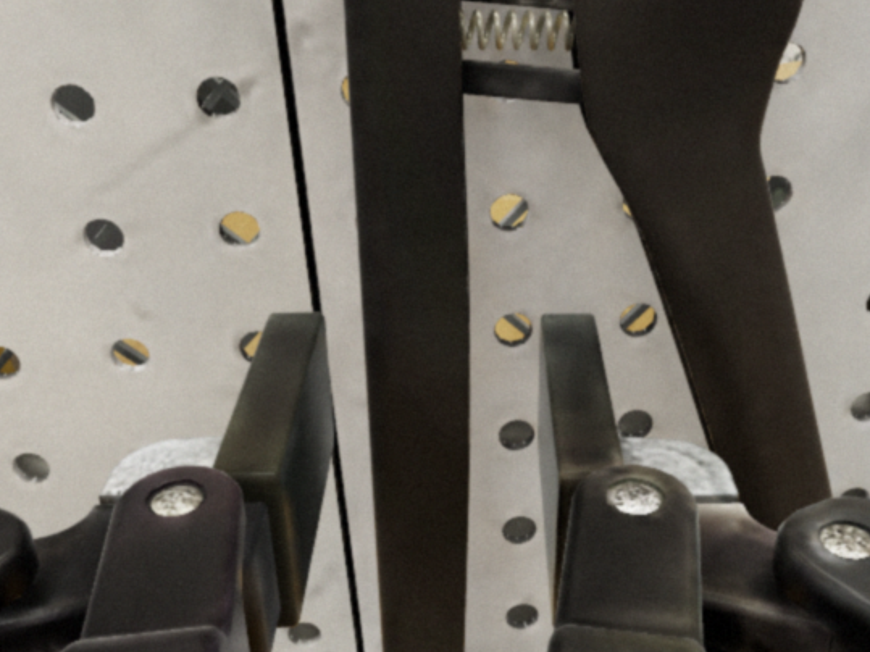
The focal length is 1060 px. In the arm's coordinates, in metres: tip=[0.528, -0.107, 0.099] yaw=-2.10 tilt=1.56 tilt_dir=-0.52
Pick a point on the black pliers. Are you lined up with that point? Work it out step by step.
Black pliers: at (644, 70)
Going straight down, the gripper lands at: (442, 489)
Gap right in the image ≈ 0.029 m
Gap up in the image ≈ 0.009 m
Image right, in the arm's axes = (cos(yaw), sin(yaw)) = (cos(-2.10), sin(-2.10)) = (-0.505, -0.863)
Image up, in the arm's axes = (-sin(yaw), cos(yaw)) = (0.863, -0.505)
Move = gap right × image right + gap up × image up = 0.029 × (-0.505, -0.863) + 0.009 × (0.863, -0.505) = (-0.007, -0.030) m
Target = tip + move = (0.528, -0.107) + (-0.007, -0.030) = (0.521, -0.137) m
Distance to move = √((-0.007)² + (-0.030)²) = 0.031 m
Lined up (within 0.02 m)? 0.031 ≥ 0.02, so no
